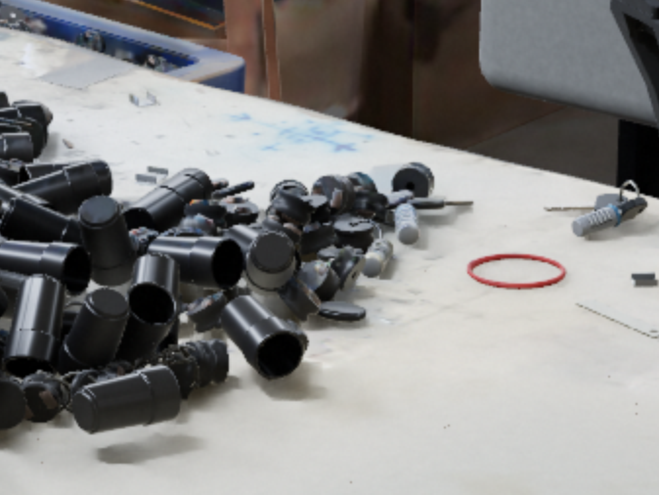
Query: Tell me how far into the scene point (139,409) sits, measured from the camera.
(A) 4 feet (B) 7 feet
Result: (B)
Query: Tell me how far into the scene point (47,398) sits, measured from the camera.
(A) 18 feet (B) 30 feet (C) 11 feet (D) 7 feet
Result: (D)
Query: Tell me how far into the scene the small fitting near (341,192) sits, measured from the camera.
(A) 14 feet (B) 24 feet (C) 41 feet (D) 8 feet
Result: (D)
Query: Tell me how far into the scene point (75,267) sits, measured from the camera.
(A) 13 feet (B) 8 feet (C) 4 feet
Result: (B)
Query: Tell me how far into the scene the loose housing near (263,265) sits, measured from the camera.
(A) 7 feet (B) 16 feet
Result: (A)
